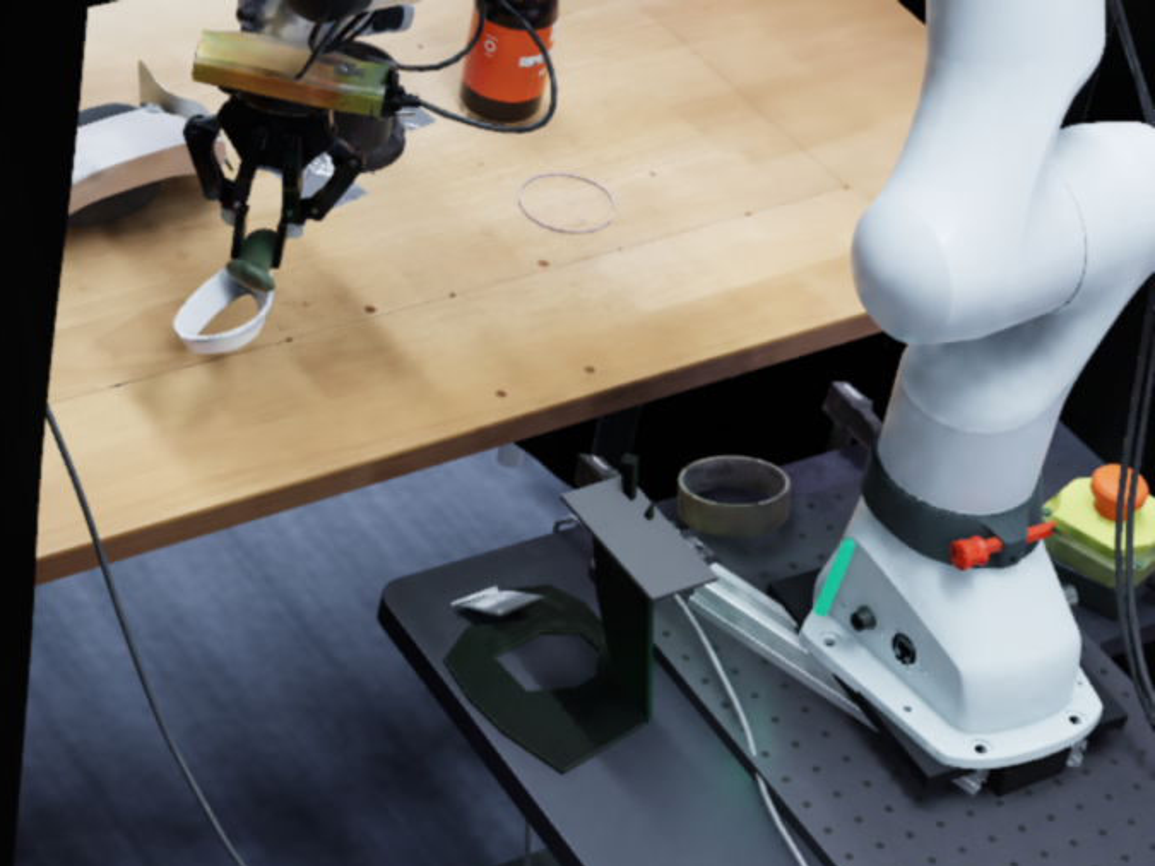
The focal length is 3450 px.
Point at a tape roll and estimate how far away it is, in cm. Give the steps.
Location: (728, 524)
Endpoints: (678, 496), (788, 496)
Size in the image = 788 - 678 = 110 px
Physical size ≈ 8.0 cm
Distance from the camera = focal length × physical size / size in the image = 3450 × 8.0 / 110 = 250.9 cm
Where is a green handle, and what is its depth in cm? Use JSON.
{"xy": [230, 283], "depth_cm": 251.9}
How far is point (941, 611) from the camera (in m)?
2.311
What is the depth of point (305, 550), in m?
3.717
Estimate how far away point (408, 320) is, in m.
2.640
